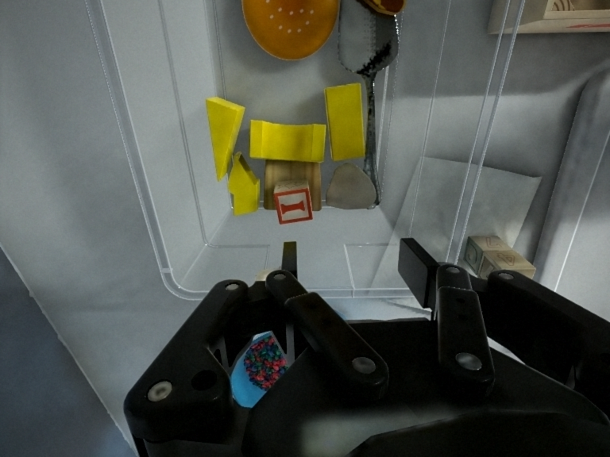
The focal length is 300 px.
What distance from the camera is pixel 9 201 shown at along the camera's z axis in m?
0.299

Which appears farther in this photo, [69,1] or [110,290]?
[110,290]

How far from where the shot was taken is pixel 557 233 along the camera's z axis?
305mm

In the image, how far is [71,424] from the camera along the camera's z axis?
1.263ft

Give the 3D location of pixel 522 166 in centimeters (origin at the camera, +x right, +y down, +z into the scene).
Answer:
(20.9, -6.0, 28.6)

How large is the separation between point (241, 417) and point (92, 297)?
368 mm

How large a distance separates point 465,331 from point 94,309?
0.416 meters

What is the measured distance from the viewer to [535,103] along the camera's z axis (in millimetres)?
261

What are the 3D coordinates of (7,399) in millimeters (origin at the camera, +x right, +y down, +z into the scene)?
(-313, 180, 313)

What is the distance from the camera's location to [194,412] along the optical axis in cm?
6.8

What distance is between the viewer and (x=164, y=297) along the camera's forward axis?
355 millimetres

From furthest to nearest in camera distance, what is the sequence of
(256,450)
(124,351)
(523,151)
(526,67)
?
(124,351) → (523,151) → (526,67) → (256,450)

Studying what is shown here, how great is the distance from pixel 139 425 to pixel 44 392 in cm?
42.4

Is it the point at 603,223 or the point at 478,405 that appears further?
the point at 603,223

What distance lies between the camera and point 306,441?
6.2 centimetres

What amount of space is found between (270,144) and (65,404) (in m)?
0.424

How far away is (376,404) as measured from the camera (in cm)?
6.9
